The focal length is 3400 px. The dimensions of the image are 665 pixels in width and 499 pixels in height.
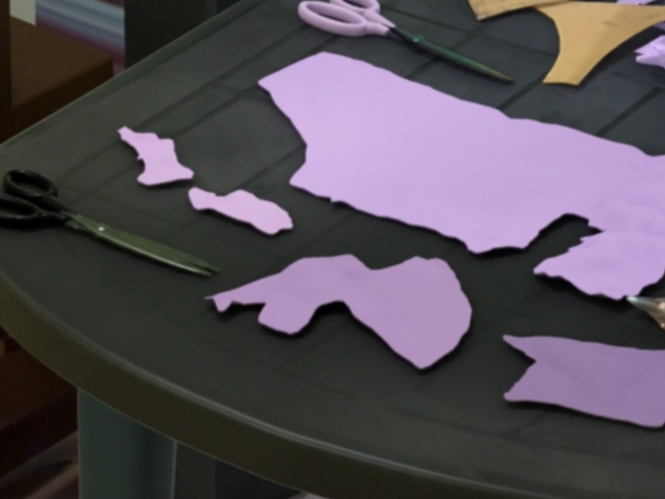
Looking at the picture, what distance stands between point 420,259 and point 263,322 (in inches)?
6.17

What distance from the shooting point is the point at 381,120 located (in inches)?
103.70

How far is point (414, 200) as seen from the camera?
99.08 inches

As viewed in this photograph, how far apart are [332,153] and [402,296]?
241mm

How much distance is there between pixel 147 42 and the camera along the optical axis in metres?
3.149

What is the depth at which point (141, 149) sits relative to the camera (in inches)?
100.66

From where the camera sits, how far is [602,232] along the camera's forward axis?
2.466 meters

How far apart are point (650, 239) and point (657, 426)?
0.260 meters

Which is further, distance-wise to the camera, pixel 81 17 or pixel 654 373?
pixel 81 17

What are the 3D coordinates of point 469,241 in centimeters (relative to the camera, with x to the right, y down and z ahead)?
(9.9, -0.6, 246.3)

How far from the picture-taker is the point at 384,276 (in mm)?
2392

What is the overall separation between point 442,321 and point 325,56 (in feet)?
1.497

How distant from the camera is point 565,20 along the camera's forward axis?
282.5 centimetres

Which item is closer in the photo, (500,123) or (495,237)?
(495,237)

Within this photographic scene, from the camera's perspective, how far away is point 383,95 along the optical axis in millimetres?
2674

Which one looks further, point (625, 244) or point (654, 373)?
point (625, 244)

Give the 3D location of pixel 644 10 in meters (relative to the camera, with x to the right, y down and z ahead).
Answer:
(0.260, -0.199, 2.826)
